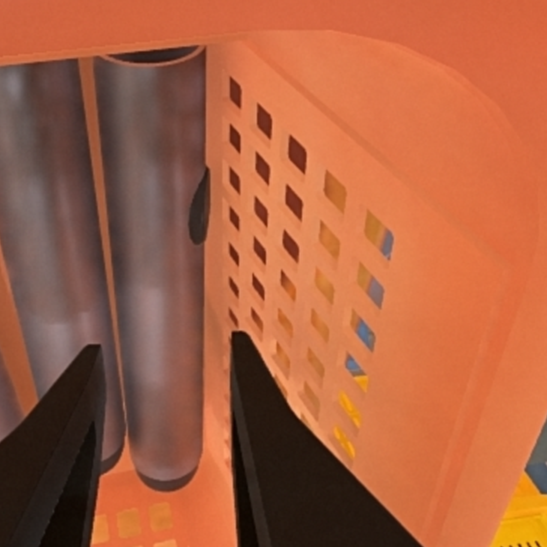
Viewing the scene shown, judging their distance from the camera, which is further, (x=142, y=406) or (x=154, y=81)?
(x=142, y=406)

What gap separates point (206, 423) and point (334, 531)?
161 mm

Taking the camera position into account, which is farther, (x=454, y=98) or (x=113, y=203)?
(x=113, y=203)

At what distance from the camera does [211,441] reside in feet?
0.786

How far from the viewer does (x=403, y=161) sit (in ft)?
0.334

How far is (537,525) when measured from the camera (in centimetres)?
111.7

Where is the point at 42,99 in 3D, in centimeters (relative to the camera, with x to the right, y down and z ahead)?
(-4.2, -3.2, 13.0)

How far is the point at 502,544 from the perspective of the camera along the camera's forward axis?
1.091 metres

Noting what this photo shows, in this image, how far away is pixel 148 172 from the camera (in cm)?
14.6

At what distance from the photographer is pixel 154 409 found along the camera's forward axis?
197 millimetres

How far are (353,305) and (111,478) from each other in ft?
0.511

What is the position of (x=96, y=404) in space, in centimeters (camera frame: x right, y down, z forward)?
(-3.4, 2.5, 13.9)

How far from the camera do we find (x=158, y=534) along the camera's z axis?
0.240 metres

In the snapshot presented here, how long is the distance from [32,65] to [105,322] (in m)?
0.072

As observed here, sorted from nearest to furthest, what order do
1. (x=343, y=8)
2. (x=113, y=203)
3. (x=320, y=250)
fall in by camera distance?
(x=343, y=8) < (x=320, y=250) < (x=113, y=203)

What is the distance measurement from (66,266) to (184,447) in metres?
0.077

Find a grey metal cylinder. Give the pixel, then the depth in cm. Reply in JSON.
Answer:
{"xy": [164, 292], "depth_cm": 16.9}

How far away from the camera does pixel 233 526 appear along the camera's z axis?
0.780 ft
